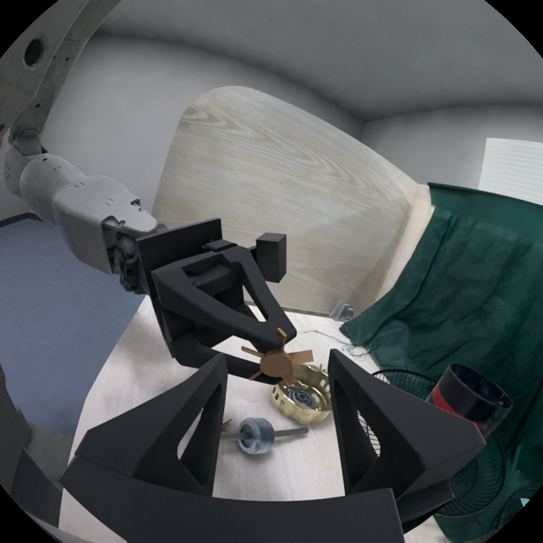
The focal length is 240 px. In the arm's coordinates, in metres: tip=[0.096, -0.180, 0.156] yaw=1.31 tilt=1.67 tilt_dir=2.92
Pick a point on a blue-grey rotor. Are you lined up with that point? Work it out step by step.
Blue-grey rotor: pixel (256, 434)
Going straight down, the gripper lands at: (218, 482)
Error right in the picture ≈ 0.022 m
Error up in the picture ≈ 0.043 m
Picture right, in the arm's axes = (cos(yaw), sin(yaw)) = (cos(1.31), sin(1.31)) = (0.258, 0.966)
Picture up, in the arm's axes = (-sin(yaw), cos(yaw)) = (-0.966, 0.258)
Move = error right * picture right + error up * picture up = 0.022 * (0.258, 0.966) + 0.043 * (-0.966, 0.258) = (-0.036, 0.032) m
Goal = tip + move = (0.096, -0.180) + (-0.036, 0.032) = (0.060, -0.148) m
Length of the move = sqrt((-0.036)^2 + 0.032^2) = 0.048 m
Lined up (within 0.02 m)? 0.048 >= 0.02, so no
